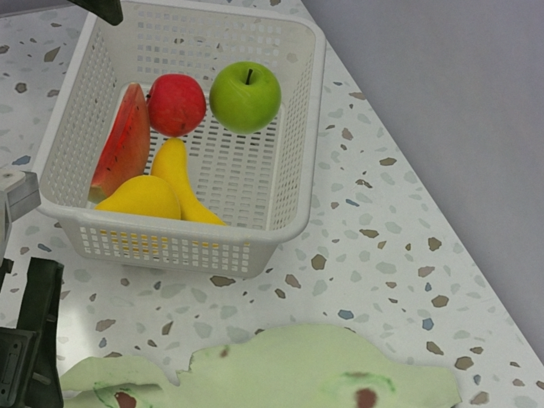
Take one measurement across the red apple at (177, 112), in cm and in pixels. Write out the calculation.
Real size ≈ 6.9 cm
Edge pixels: (171, 73), (181, 136)
Size in the image = √((181 − 171)² + (136 − 73)²) = 64 px
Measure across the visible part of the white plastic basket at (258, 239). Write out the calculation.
Real size ≈ 26.5 cm
Edge pixels: (49, 119), (316, 152)
Size in the image = √((316 − 49)² + (152 − 119)²) = 269 px
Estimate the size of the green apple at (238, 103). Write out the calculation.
Real size ≈ 8.1 cm
Edge pixels: (219, 123), (271, 71)
Size in the image = √((271 − 219)² + (123 − 71)²) = 74 px
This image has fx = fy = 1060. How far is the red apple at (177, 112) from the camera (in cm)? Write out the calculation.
Depth = focal length × real size ÷ size in the image = 1060 × 6.9 ÷ 64 = 114.3 cm
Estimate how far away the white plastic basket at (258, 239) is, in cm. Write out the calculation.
Depth = focal length × real size ÷ size in the image = 1060 × 26.5 ÷ 269 = 104.4 cm
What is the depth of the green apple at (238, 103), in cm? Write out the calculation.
Depth = focal length × real size ÷ size in the image = 1060 × 8.1 ÷ 74 = 116.0 cm
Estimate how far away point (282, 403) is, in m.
0.965
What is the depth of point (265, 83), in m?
1.155
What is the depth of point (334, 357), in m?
1.003
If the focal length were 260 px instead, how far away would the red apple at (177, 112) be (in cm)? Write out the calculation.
Depth = focal length × real size ÷ size in the image = 260 × 6.9 ÷ 64 = 28.0 cm
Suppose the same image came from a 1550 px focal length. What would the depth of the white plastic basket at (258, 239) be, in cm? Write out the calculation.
Depth = focal length × real size ÷ size in the image = 1550 × 26.5 ÷ 269 = 152.7 cm
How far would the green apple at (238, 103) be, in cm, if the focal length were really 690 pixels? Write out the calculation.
Depth = focal length × real size ÷ size in the image = 690 × 8.1 ÷ 74 = 75.5 cm
